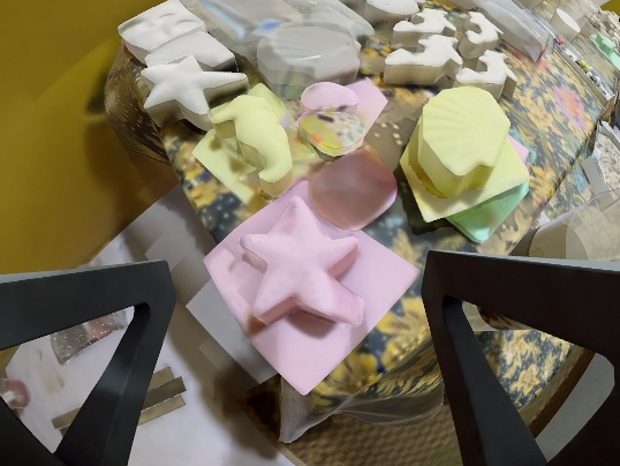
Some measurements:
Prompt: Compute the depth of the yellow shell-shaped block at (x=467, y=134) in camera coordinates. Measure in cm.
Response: It's about 12.2 centimetres away.

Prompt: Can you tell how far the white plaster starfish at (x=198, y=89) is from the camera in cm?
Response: I'd estimate 15.3 centimetres.

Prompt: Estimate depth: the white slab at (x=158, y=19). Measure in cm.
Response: 17.4 centimetres, roughly.

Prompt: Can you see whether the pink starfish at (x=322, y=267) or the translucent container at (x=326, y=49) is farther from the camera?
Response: Looks like the translucent container.

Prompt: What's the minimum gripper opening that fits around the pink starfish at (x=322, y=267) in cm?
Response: Something like 8.5 centimetres.

